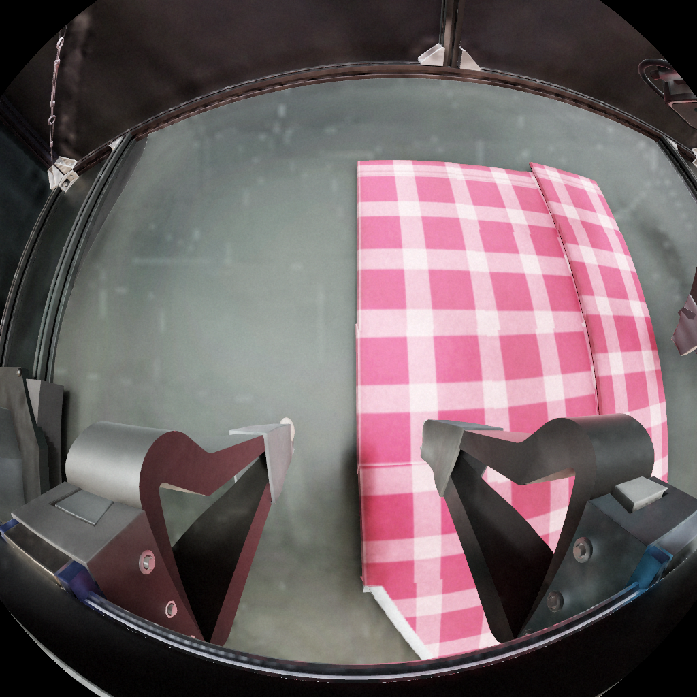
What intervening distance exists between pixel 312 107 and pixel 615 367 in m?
0.348

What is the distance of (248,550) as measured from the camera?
61 mm

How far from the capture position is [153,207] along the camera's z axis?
21.5 centimetres

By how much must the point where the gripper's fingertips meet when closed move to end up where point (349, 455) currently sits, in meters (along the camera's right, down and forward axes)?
(-0.002, 0.021, 0.041)

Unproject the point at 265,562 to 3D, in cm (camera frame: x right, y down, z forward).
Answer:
(-4.8, 12.3, 13.5)

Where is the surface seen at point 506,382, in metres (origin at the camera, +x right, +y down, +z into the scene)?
(0.087, 0.018, 0.146)

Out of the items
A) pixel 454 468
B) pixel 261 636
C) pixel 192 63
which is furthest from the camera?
pixel 192 63

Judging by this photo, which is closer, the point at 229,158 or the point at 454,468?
the point at 454,468

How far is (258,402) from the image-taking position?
0.160 meters

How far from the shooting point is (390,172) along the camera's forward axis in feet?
0.623

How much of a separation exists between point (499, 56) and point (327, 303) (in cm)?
39.4

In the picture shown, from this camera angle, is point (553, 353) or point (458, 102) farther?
point (458, 102)

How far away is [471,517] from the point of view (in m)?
0.064

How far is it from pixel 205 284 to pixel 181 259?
0.124 feet

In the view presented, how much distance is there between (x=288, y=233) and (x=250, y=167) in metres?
0.093

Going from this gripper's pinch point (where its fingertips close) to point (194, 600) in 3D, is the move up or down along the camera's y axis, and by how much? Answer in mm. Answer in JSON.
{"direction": "down", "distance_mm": 21}

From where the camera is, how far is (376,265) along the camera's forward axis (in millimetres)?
170

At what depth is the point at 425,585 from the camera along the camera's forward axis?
120 millimetres

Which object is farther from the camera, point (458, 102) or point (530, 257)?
point (458, 102)

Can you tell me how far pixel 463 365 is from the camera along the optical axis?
150mm

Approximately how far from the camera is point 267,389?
161 mm

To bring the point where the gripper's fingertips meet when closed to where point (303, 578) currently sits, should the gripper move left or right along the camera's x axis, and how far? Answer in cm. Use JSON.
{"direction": "left", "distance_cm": 2.9}

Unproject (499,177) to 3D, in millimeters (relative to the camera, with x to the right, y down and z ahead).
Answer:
(117, -132, 183)

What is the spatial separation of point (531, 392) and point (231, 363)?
0.575ft

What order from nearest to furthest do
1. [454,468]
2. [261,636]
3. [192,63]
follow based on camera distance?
[454,468] < [261,636] < [192,63]

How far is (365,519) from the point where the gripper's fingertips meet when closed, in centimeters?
5.9

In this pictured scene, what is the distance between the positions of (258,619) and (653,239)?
0.453 meters
